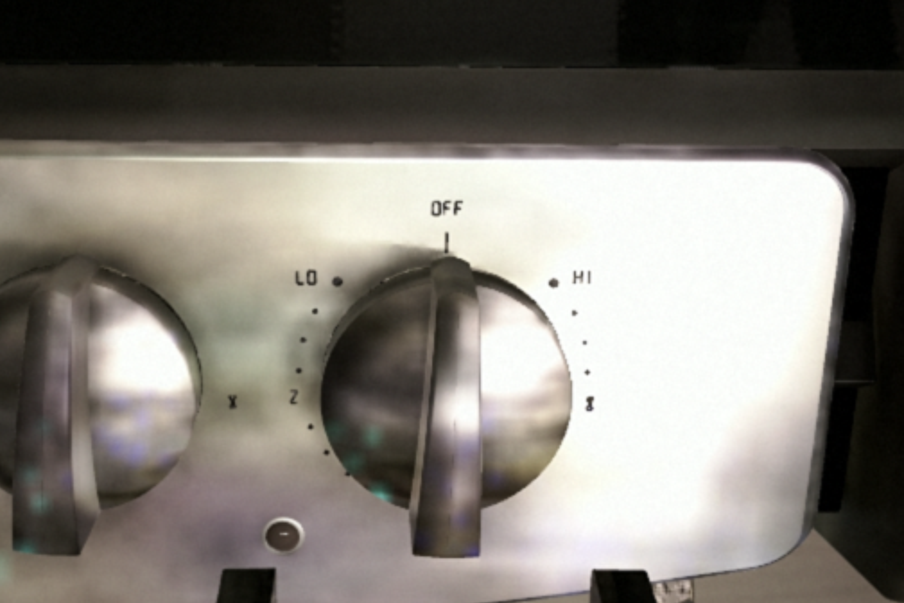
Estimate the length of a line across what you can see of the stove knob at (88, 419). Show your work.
True span ≈ 5.2 cm
Edges: (14, 276), (130, 500)
Span in pixels = √((130 − 14)² + (500 − 276)²) = 252 px
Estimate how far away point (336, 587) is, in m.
0.30
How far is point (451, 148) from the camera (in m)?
0.27
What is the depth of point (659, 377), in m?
0.28
